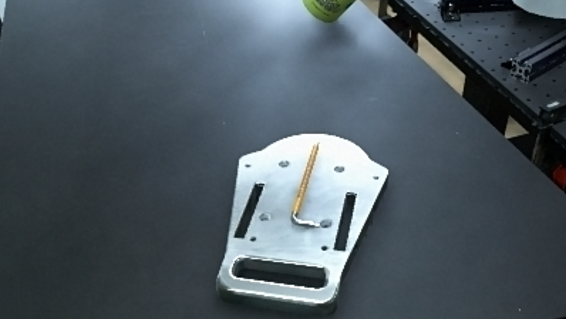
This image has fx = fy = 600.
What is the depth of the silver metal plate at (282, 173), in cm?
69.0
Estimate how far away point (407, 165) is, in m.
0.76
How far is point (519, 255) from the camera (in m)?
0.63
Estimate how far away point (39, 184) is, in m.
0.80
